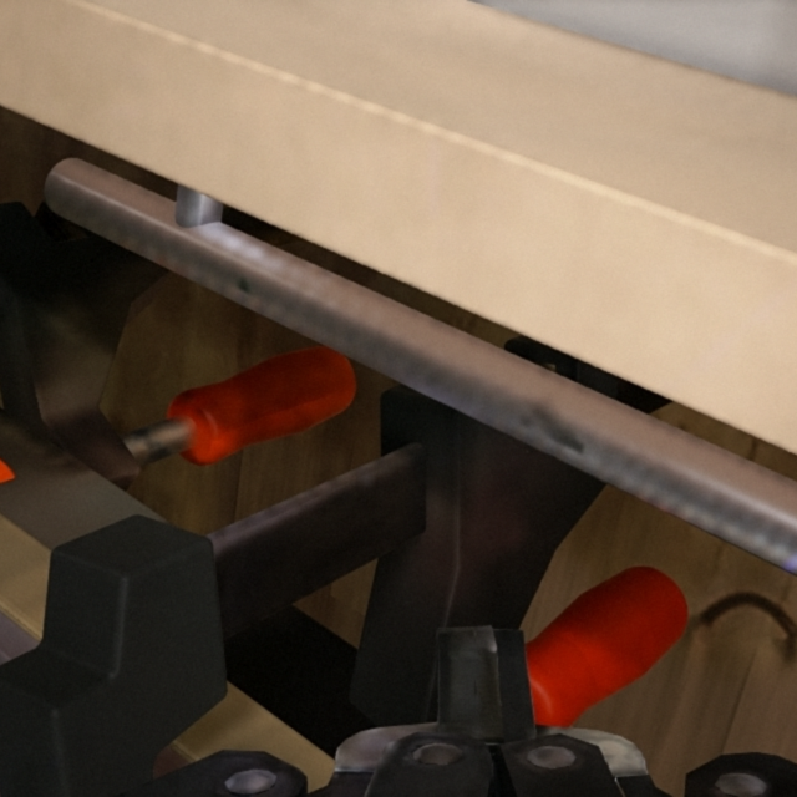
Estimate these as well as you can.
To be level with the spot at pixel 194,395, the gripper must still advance 7.8 inches.
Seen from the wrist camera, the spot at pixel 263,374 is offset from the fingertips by 2.4 inches to the left.
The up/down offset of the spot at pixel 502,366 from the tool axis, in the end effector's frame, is 1.6 inches up.
